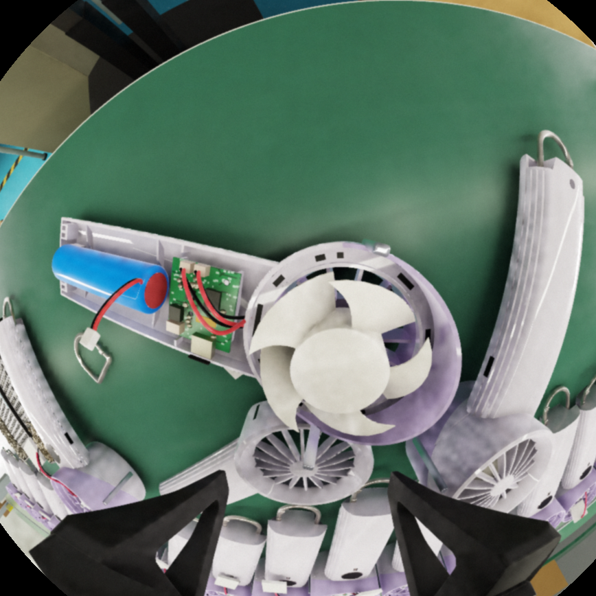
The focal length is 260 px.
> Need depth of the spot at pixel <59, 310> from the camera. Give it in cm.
12 cm
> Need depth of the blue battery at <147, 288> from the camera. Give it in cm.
8 cm
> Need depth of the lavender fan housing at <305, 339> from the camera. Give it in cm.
6 cm
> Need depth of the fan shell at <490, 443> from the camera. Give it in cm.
7 cm
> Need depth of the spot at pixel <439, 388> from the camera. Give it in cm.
7 cm
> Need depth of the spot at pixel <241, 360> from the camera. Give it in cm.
9 cm
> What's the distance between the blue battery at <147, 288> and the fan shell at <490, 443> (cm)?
14 cm
